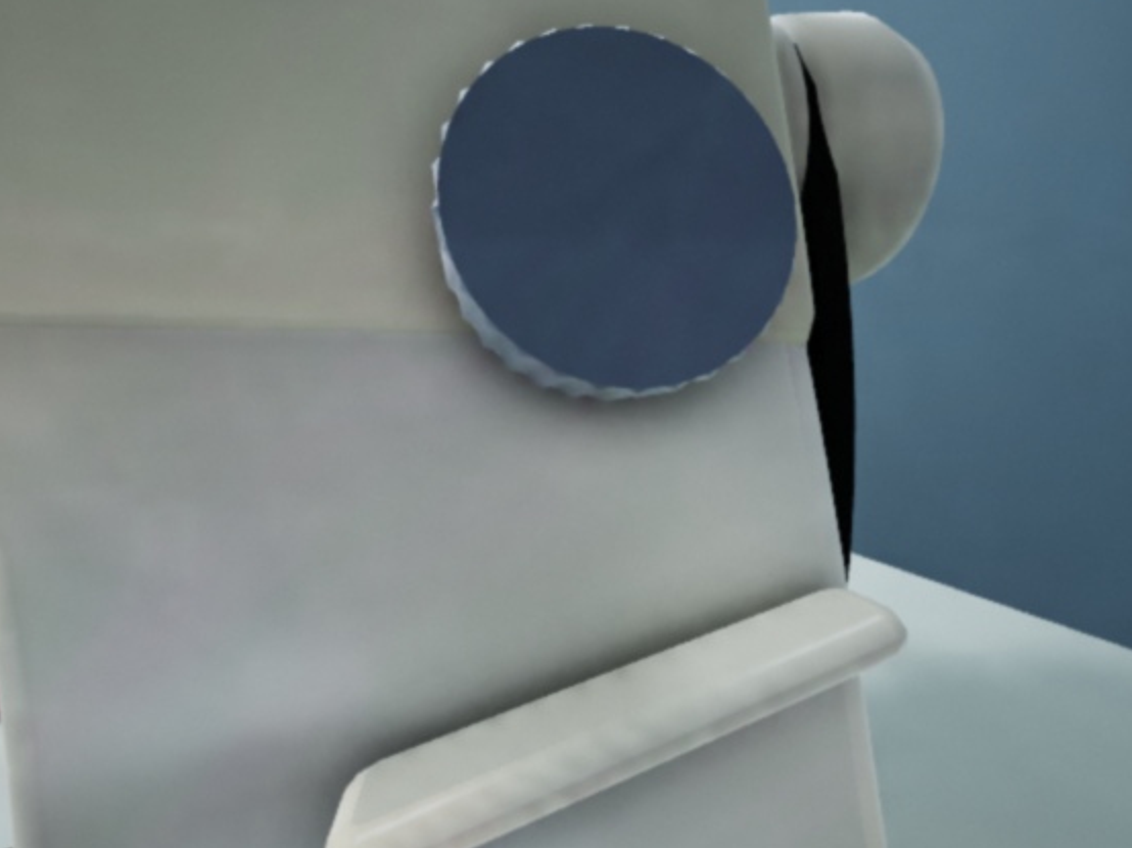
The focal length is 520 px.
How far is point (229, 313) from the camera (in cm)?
7.2
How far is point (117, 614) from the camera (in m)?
0.06
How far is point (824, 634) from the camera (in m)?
0.07
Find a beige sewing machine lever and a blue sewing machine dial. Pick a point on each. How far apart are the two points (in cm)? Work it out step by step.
Beige sewing machine lever: at (415, 820), depth ≈ 5.4 cm
Blue sewing machine dial: at (667, 274), depth ≈ 6.8 cm
Offset across the image ≈ 6.5 cm
Depth offset = 6.8 - 5.4 = 1.4 cm
Total distance = √(offset across the image² + depth offset²) = √(6.5² + 1.4²) = 6.6 cm
